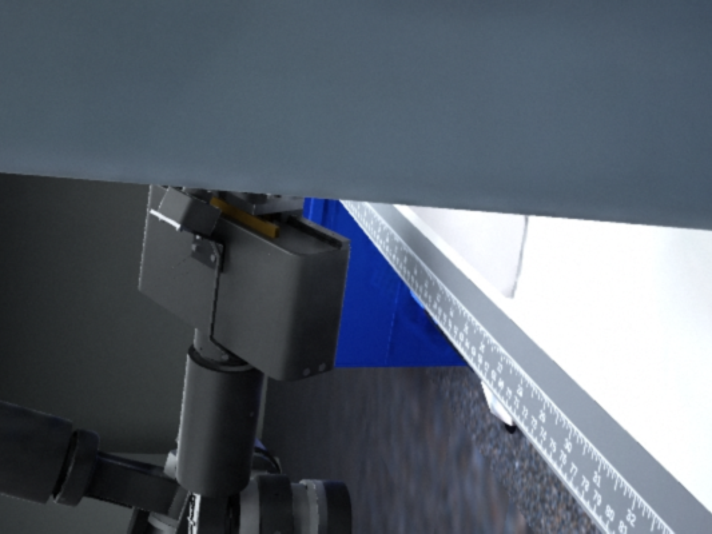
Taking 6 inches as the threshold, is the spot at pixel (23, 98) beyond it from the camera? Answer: no
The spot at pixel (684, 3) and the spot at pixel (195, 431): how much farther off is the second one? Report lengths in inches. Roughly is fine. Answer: 18 inches
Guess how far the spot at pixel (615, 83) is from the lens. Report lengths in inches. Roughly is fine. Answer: 5 inches
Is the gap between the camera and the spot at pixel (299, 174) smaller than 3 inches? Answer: no
